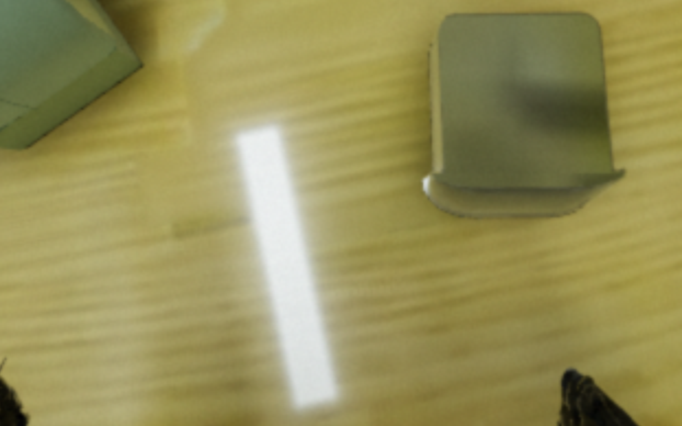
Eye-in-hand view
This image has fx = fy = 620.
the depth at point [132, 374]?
Approx. 202 millimeters.
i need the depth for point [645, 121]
Approx. 197 millimeters.
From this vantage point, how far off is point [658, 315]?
Approx. 197 millimeters.
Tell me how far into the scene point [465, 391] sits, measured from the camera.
Approx. 198 millimeters.
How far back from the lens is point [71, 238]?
Approx. 203 millimeters.
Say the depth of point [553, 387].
Approx. 198 millimeters.
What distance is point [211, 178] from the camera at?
Approx. 202 millimeters.
